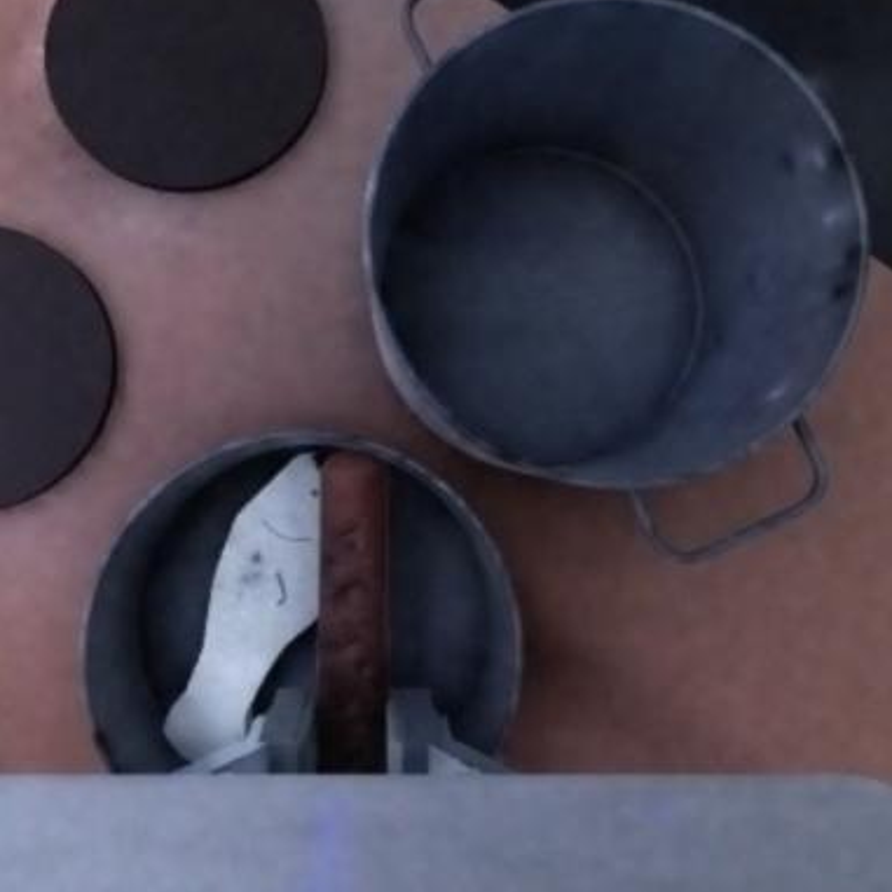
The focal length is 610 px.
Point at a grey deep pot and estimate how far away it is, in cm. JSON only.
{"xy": [691, 190], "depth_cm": 19.3}
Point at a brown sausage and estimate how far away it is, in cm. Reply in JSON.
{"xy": [340, 659], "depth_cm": 15.7}
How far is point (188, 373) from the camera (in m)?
0.211
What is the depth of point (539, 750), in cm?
20.3
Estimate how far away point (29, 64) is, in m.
0.217
